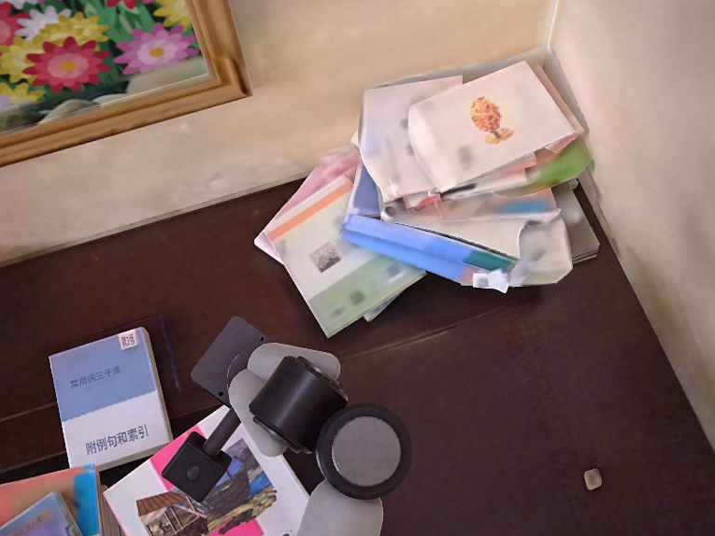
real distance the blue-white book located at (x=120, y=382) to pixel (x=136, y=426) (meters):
0.07
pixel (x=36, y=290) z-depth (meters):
1.36
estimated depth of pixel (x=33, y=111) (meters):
1.12
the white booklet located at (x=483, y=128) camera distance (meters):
1.28
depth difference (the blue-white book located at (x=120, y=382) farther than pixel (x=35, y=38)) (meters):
0.24
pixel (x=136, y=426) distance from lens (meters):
1.23
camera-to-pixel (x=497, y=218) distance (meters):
1.28
